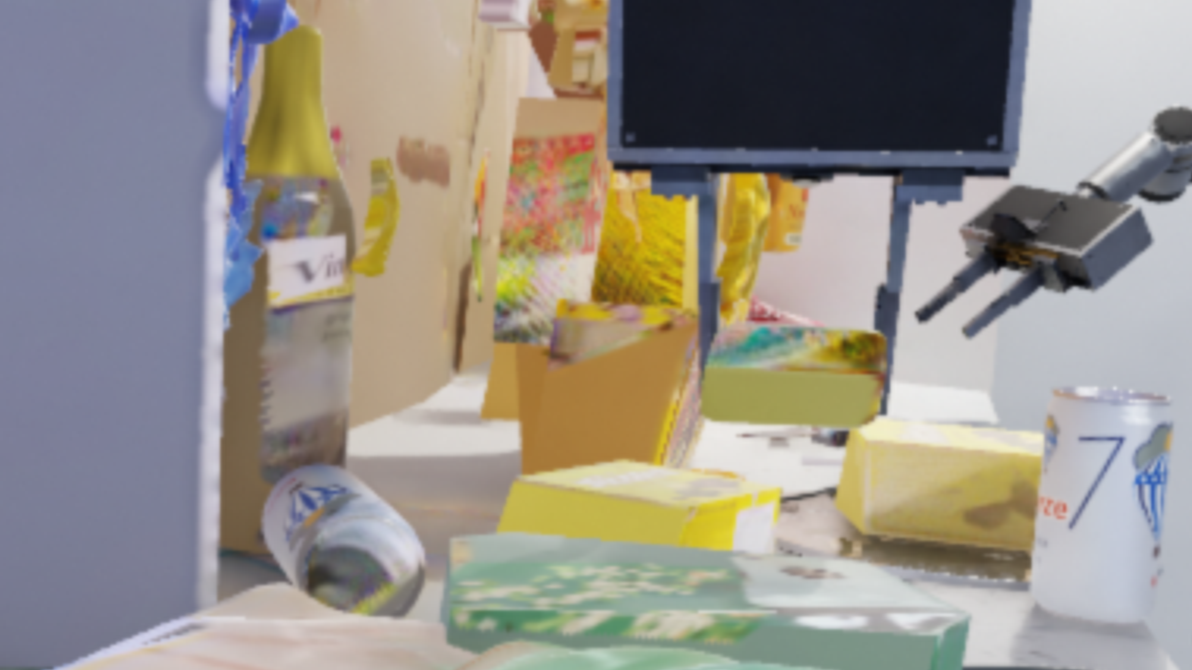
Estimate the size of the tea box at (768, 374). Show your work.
Physical size ≈ 6.8 cm
Opposite edges: (705, 371), (883, 380)
Apparent size = sqrt((883 - 705)^2 + (380 - 371)^2) = 178 px
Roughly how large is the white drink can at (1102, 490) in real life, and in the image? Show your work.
Physical size ≈ 12.5 cm
Opposite edges: (1090, 622), (1112, 390)
Apparent size = sqrt((1112 - 1090)^2 + (622 - 390)^2) = 233 px
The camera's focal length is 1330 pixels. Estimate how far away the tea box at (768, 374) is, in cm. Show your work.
Distance = focal length * physical size / apparent size = 1330 * 6.8 / 178 = 50.8 cm
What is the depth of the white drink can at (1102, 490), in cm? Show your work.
Distance = focal length * physical size / apparent size = 1330 * 12.5 / 233 = 71.4 cm
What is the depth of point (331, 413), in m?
0.73
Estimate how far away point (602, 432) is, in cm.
83.9
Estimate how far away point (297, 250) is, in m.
0.71
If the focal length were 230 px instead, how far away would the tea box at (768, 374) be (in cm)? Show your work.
Distance = focal length * physical size / apparent size = 230 * 6.8 / 178 = 8.8 cm
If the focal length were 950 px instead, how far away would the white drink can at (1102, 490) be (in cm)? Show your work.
Distance = focal length * physical size / apparent size = 950 * 12.5 / 233 = 51.0 cm
